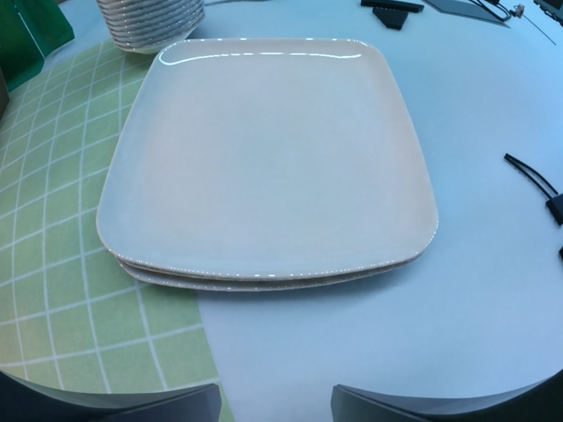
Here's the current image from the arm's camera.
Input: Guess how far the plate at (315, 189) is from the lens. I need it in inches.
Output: around 7.6 inches
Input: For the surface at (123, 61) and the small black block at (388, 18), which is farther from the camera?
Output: the small black block at (388, 18)
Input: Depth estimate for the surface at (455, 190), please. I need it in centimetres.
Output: around 22.8 centimetres
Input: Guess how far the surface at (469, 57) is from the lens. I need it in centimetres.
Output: around 33.7 centimetres
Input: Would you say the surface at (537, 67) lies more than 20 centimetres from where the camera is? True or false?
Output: true
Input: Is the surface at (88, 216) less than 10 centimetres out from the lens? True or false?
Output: false
